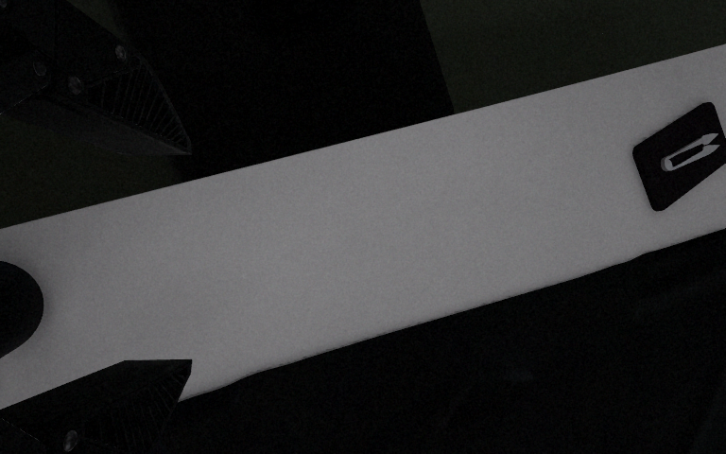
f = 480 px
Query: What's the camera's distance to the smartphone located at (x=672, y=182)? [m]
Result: 0.537 m.
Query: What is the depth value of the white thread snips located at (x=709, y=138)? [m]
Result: 0.563 m.
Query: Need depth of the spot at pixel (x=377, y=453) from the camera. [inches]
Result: 14.6 in.
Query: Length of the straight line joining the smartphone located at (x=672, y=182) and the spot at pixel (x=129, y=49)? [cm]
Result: 57.5 cm.
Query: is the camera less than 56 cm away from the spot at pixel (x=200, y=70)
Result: No.
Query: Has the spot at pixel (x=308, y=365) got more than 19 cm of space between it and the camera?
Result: Yes.
